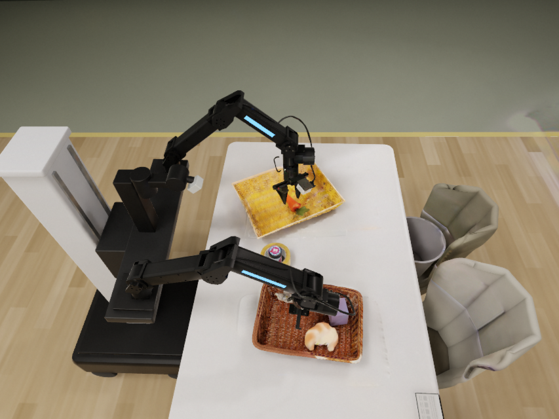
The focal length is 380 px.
**Question:** How far away from the viewer does the croissant at x=313, y=336 sit? [m]
**Answer:** I'd say 1.20 m.

**Question:** How far away from the viewer does the chair at x=480, y=336 sit? [m]
**Answer:** I'd say 1.33 m.

**Question:** How far away from the viewer does point x=450, y=353 sit? [m]
**Answer:** I'd say 1.46 m.

**Question:** How far away from the viewer does point x=73, y=312 sit? [m]
**Answer:** I'd say 2.12 m.

